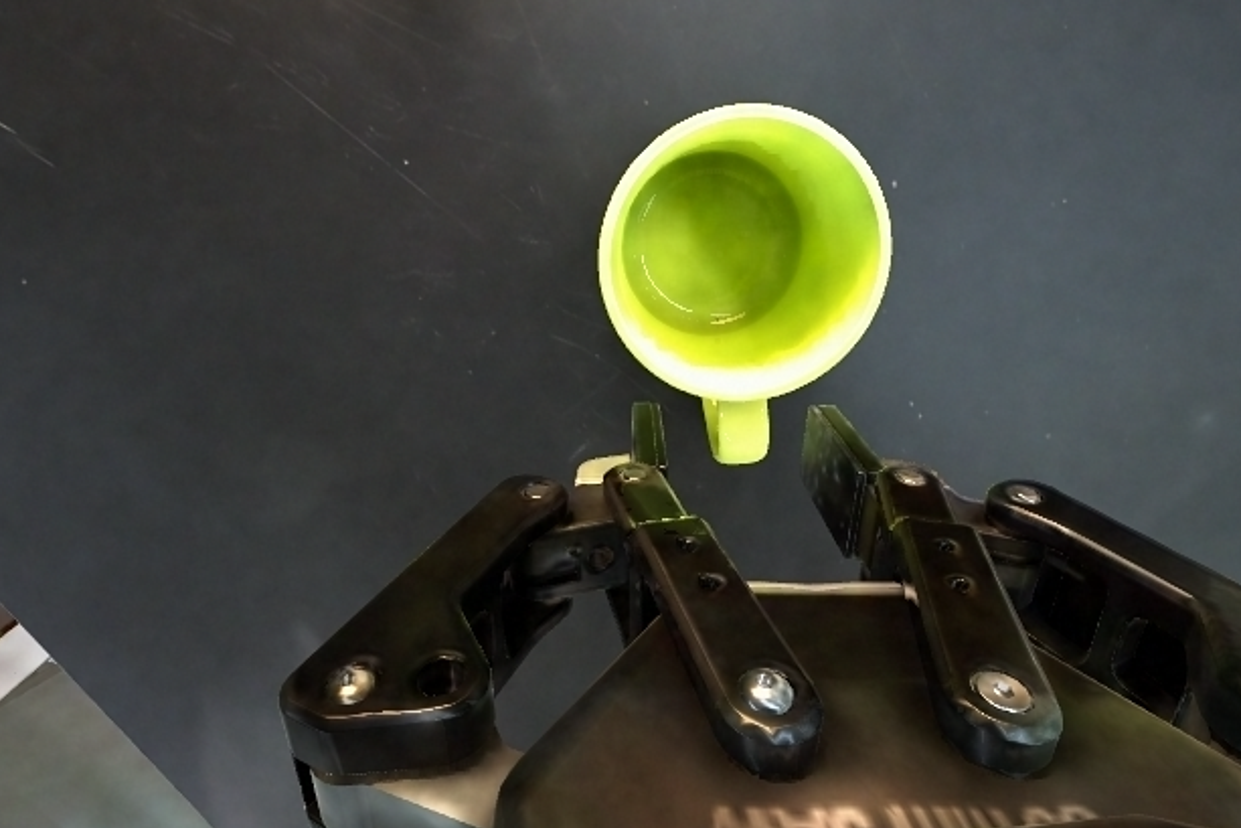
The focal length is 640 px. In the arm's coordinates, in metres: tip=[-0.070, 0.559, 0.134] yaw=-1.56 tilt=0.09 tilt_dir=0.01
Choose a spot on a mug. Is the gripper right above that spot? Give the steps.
Mug: pixel (731, 262)
Spot straight below the gripper: (685, 339)
Offset right in the picture ~ 0.017 m
Offset up in the picture ~ 0.036 m
Picture right, in the arm's axes = (cos(yaw), sin(yaw)) = (cos(-1.56), sin(-1.56)) = (0.011, -1.000)
Picture up, in the arm's axes = (-sin(yaw), cos(yaw)) = (1.000, 0.011)
Move = offset right * picture right + offset up * picture up = 0.017 * (0.011, -1.000) + 0.036 * (1.000, 0.011) = (0.036, -0.017) m
New position = tip + move = (-0.070, 0.559) + (0.036, -0.017) = (-0.034, 0.542) m
Distance to move = sqrt(0.036**2 + (-0.017)**2) = 0.040 m
Lined up (within 0.02 m)? 0.040 >= 0.02, so no
